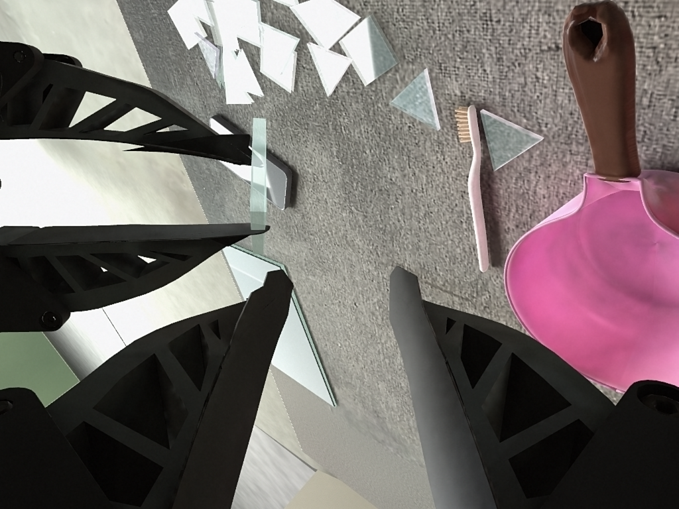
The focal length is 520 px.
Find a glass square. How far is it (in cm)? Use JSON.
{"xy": [370, 62], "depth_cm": 49.1}
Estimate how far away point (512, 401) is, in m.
0.083
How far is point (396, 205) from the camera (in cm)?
59.2
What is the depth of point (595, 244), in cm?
44.5
